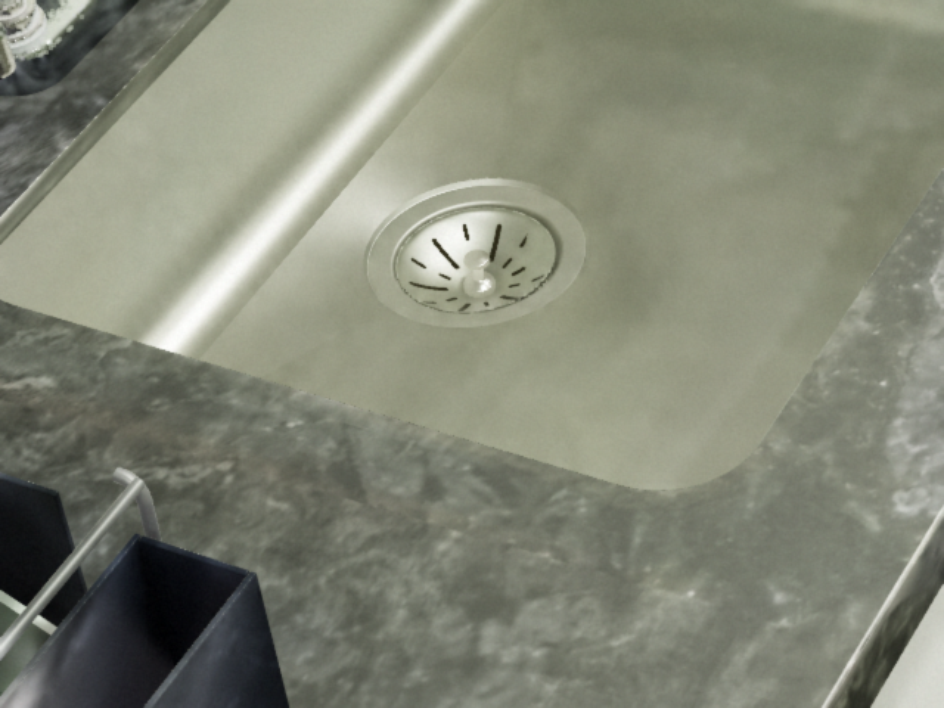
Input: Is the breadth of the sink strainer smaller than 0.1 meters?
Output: Yes
